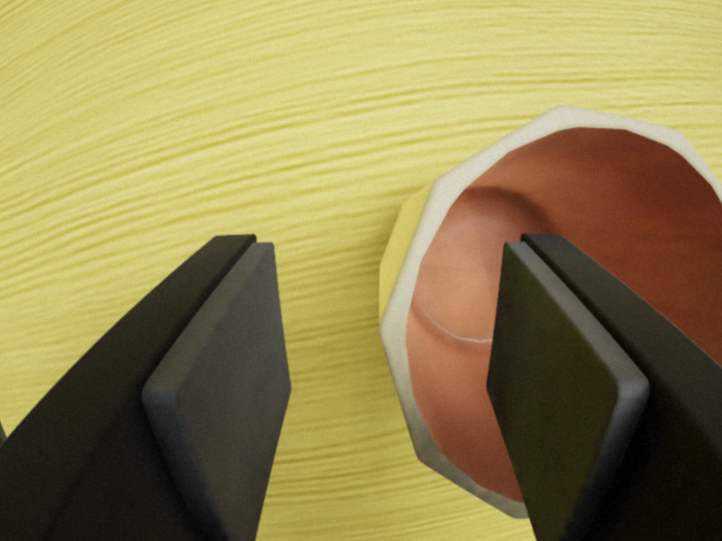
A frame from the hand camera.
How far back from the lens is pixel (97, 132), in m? 0.167 meters
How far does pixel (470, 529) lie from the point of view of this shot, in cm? 18.1 centimeters
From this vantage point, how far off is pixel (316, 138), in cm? 16.4 centimeters
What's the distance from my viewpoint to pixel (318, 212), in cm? 16.7 centimeters
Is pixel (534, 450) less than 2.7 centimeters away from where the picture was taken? no
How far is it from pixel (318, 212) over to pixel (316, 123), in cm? 3.5 centimeters
